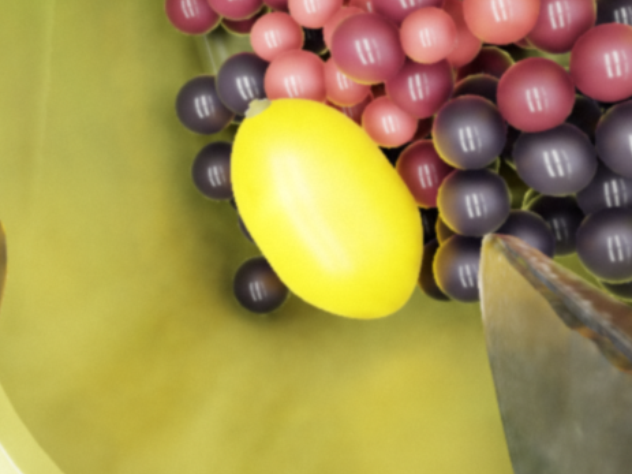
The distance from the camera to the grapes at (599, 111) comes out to 10.1 inches.
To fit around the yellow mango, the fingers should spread 1.9 inches.
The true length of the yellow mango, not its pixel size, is 3.2 inches.
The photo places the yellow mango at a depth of 9.6 inches.
